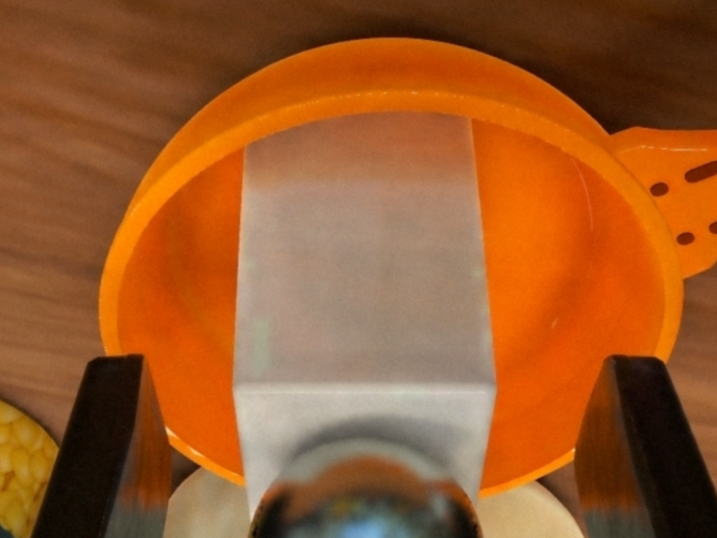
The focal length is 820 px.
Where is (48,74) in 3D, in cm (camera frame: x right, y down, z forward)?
(-5.1, -3.2, 13.5)

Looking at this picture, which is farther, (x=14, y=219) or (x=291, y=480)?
(x=14, y=219)

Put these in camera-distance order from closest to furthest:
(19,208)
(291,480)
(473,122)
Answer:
(291,480) → (473,122) → (19,208)

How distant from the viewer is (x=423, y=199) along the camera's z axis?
11.1cm

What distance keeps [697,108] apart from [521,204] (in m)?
0.031

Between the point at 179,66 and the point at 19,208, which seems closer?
the point at 179,66

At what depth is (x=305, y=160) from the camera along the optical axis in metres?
0.117

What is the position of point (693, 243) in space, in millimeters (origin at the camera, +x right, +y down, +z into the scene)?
(47, -4, 116)

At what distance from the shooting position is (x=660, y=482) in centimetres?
8.0

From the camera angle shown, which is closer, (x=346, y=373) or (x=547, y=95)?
(x=346, y=373)

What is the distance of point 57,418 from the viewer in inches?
8.22

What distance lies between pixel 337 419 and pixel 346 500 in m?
0.013

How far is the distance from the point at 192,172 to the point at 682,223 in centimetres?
6.7

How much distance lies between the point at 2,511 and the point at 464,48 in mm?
151

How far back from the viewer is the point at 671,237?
0.115m

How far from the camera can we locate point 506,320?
0.160 m

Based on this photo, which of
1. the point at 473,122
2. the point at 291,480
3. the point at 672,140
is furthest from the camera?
the point at 473,122

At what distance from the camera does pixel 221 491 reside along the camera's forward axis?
191mm

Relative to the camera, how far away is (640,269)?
0.437ft

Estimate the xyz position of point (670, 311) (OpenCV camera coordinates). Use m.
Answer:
(0.047, 0.007, 0.125)

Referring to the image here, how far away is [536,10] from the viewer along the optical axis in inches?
4.75

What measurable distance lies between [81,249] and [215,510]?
0.068 m

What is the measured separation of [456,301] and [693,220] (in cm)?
4.0
